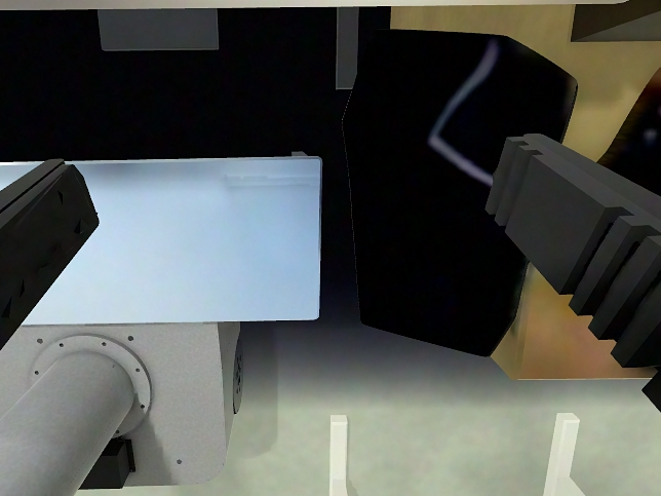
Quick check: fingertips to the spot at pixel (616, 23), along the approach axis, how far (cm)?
Ignoring sideways offset, the spot at pixel (616, 23) is ahead of the fingertips along the tool axis by 26 cm.
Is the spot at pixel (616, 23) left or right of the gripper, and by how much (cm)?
The left/right displacement of the spot at pixel (616, 23) relative to the tool tip is 27 cm right.
